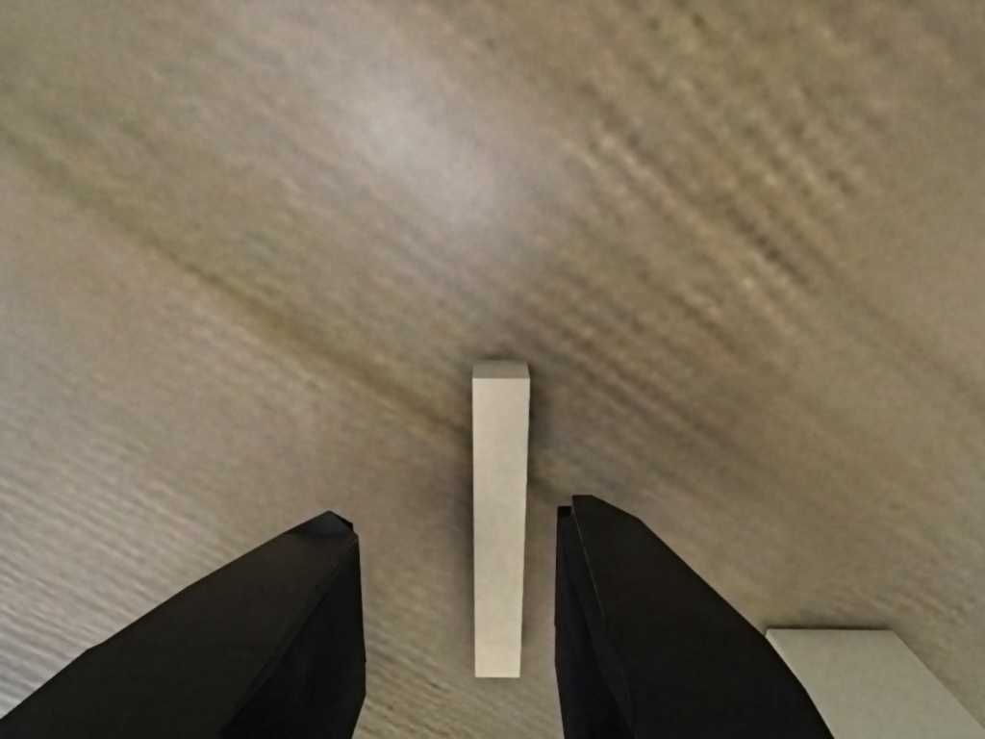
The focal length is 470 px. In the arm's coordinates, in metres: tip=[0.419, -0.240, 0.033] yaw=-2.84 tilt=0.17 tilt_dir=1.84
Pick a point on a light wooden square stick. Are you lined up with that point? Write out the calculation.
Light wooden square stick: at (491, 441)
Spot straight below the gripper: (471, 488)
Offset right in the picture ≈ 0.004 m
Offset up in the picture ≈ 0.017 m
Picture right, in the arm's axes = (cos(yaw), sin(yaw)) = (cos(-2.84), sin(-2.84)) = (-0.955, -0.297)
Picture up, in the arm's axes = (-sin(yaw), cos(yaw)) = (0.297, -0.955)
Move = offset right × picture right + offset up × picture up = 0.004 × (-0.955, -0.297) + 0.017 × (0.297, -0.955) = (0.001, -0.017) m
Target = tip + move = (0.419, -0.240) + (0.001, -0.017) = (0.420, -0.257) m
Distance to move = √(0.001² + (-0.017)²) = 0.017 m
Lined up (within 0.02 m)? 0.017 < 0.02, so yes
